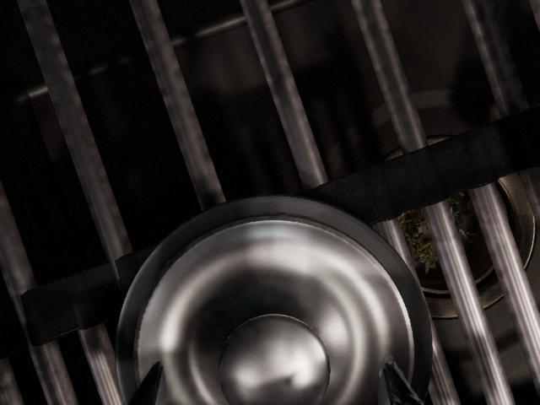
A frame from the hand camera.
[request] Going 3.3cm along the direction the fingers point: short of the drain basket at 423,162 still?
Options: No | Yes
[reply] Yes
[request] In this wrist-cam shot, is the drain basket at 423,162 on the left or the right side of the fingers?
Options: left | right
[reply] right
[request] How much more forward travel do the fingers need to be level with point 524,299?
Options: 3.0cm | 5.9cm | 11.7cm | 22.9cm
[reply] 3.0cm
